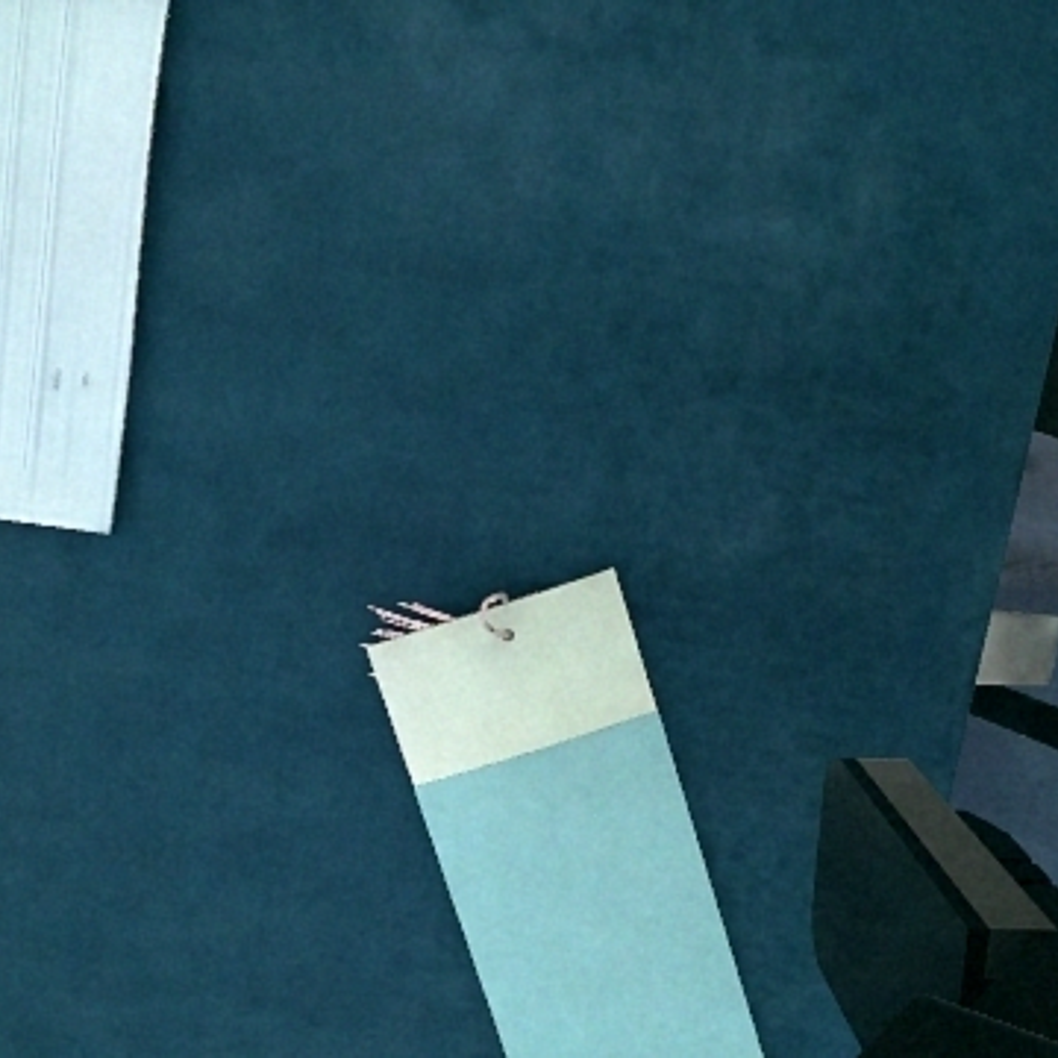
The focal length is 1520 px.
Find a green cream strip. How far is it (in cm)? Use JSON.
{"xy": [553, 944], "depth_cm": 42.2}
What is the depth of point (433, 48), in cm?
37.3
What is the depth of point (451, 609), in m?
0.404
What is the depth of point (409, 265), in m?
0.385
